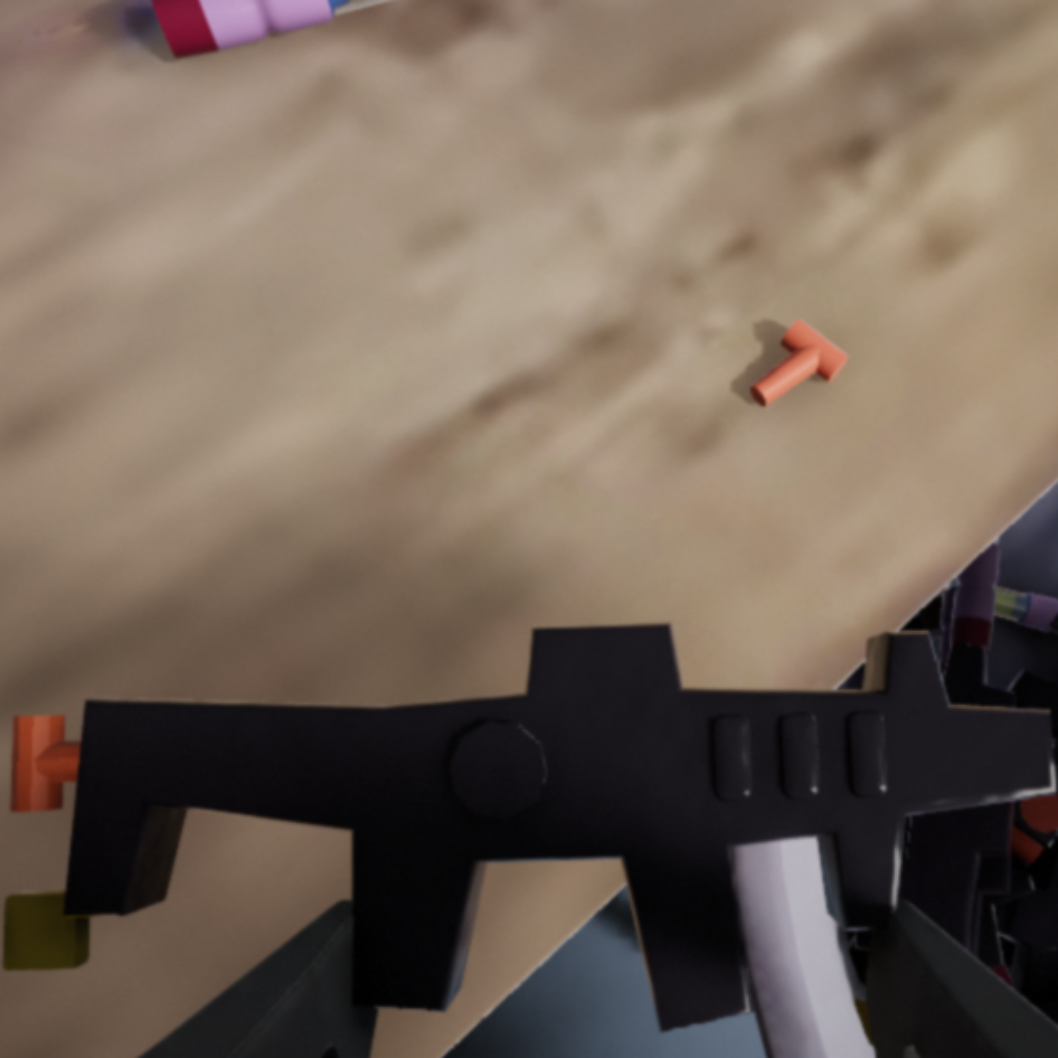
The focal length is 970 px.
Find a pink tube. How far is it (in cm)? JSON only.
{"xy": [283, 0], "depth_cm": 18.4}
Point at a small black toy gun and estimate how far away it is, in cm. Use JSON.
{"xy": [675, 755], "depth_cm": 10.0}
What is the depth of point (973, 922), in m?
0.254
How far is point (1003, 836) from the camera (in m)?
0.246
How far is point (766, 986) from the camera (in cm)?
17.9
